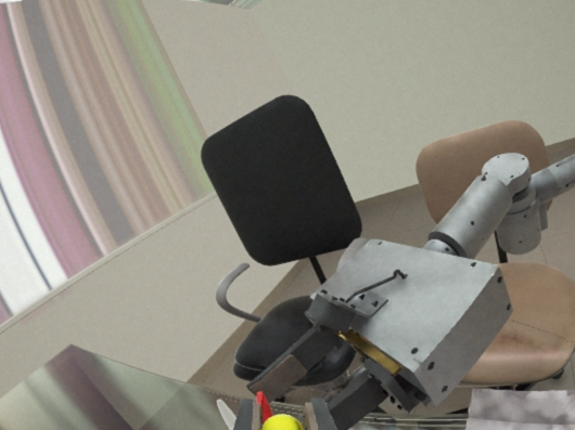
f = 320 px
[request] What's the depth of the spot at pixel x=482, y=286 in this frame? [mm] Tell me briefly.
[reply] Its depth is about 162 mm.
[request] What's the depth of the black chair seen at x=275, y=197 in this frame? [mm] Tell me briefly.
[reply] Its depth is about 1063 mm.
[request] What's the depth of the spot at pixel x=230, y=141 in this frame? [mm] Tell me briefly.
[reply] Its depth is about 1061 mm.
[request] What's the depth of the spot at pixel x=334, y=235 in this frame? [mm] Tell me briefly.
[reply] Its depth is about 1040 mm.
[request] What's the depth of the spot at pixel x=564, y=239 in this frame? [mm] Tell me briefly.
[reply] Its depth is about 1336 mm.
